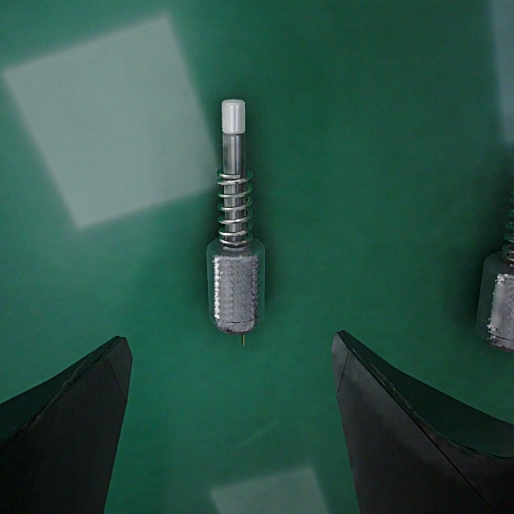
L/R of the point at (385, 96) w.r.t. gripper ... Right.
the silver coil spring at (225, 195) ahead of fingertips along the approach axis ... 49 mm.
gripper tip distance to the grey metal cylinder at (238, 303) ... 39 mm.
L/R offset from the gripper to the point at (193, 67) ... Left 12 mm.
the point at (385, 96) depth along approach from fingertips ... 74 mm.
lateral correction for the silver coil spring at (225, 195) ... Left 2 mm.
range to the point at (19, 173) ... 183 mm.
